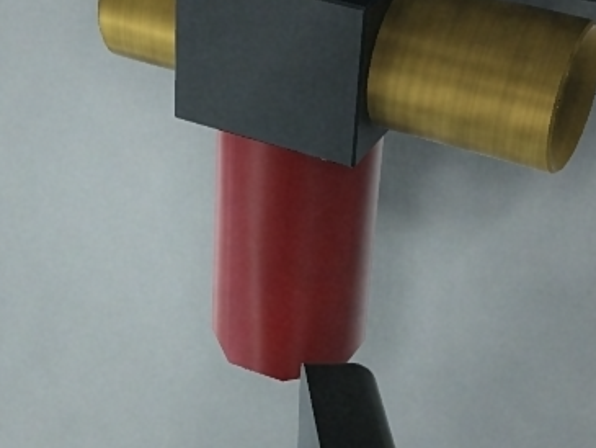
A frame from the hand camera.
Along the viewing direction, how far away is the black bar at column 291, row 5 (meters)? Approx. 0.155 m
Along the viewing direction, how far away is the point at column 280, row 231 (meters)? Approx. 0.170 m
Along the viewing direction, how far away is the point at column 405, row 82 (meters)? Approx. 0.156 m
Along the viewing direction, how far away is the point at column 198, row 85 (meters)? Approx. 0.165 m
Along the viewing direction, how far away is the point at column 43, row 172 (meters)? Approx. 0.221 m
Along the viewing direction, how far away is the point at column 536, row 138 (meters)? Approx. 0.153 m
